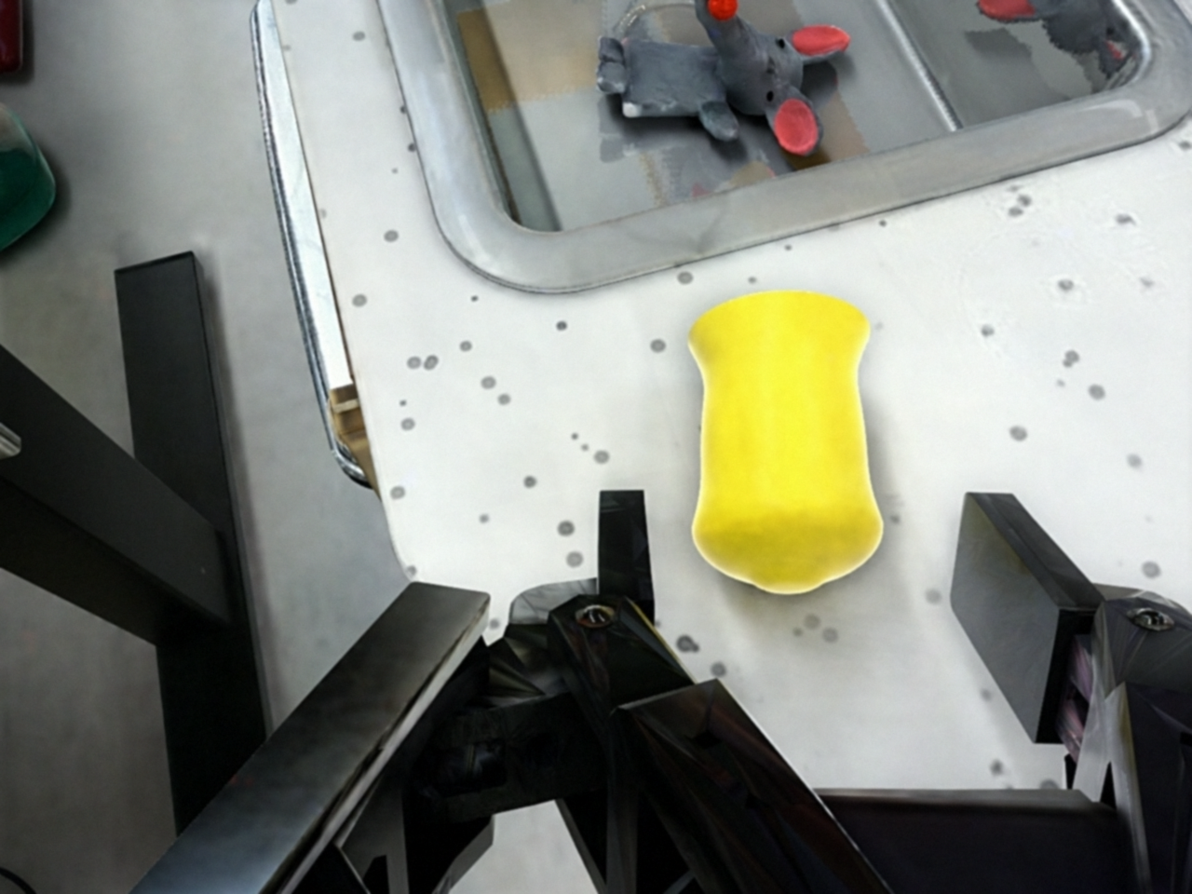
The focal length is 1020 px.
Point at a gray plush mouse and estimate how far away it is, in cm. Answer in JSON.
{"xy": [673, 86], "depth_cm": 31.5}
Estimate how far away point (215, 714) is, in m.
0.711
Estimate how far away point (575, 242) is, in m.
0.221
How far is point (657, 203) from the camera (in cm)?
31.1
